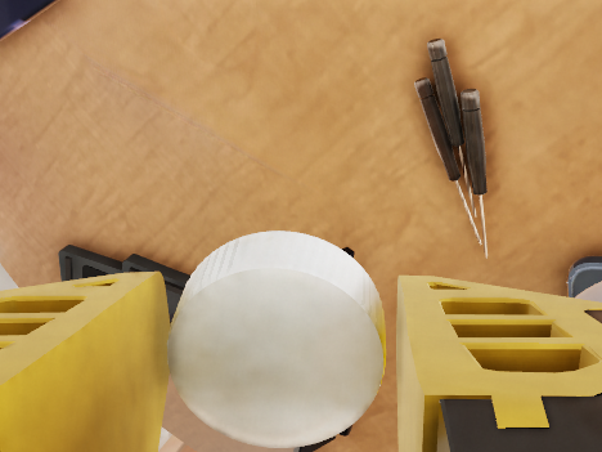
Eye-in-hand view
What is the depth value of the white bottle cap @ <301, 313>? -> It's 11.4 cm away.
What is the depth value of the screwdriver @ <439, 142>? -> It's 37.8 cm away.
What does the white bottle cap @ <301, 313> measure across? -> 2.9 cm or so.
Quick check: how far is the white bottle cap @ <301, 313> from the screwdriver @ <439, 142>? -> Around 27.3 cm, point to point.
